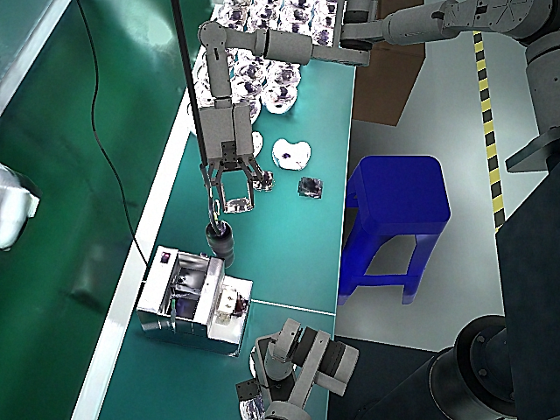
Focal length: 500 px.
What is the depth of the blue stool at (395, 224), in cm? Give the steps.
Actual size ~ 45.4 cm
Opposite edges: (391, 285), (401, 155)
Apparent size = sqrt((401 - 391)**2 + (285 - 155)**2) = 130 px
Depth = focal length * actual size / apparent size = 500 * 45.4 / 130 = 174.6 cm
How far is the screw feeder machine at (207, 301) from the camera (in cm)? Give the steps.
Actual size ~ 20.3 cm
Opposite edges: (143, 289), (249, 310)
Apparent size = sqrt((249 - 143)**2 + (310 - 289)**2) = 108 px
Depth = focal length * actual size / apparent size = 500 * 20.3 / 108 = 94.0 cm
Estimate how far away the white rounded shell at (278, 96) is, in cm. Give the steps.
Actual size ~ 7.5 cm
Opposite edges: (276, 112), (280, 85)
Apparent size = sqrt((280 - 276)**2 + (112 - 85)**2) = 27 px
Depth = focal length * actual size / apparent size = 500 * 7.5 / 27 = 138.9 cm
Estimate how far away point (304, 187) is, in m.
1.205
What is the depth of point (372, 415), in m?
1.276
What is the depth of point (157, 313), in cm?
85.9
